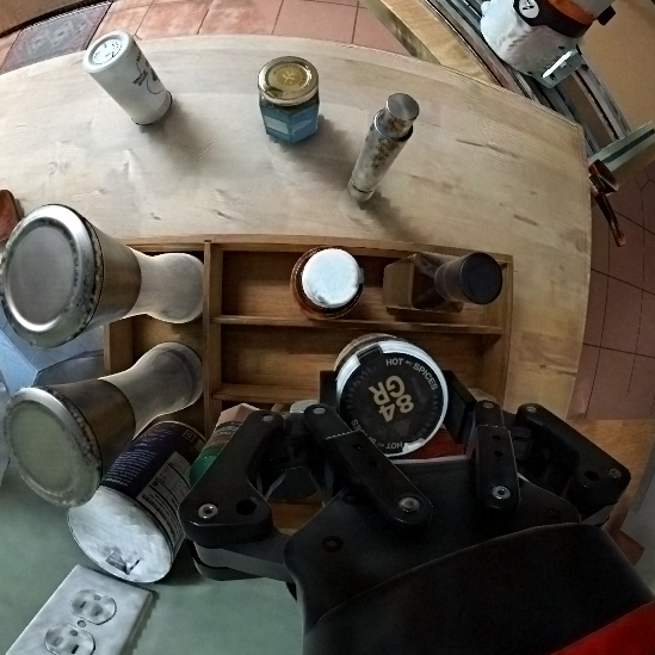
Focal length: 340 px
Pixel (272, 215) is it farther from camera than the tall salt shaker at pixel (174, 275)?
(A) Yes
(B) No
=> A
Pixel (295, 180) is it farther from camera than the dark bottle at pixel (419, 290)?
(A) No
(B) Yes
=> B
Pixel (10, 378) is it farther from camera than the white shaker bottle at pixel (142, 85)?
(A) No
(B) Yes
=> A
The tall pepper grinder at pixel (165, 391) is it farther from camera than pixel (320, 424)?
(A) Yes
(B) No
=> A
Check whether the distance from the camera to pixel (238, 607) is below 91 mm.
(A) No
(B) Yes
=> A
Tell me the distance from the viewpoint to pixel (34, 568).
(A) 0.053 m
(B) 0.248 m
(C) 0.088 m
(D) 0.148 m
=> D
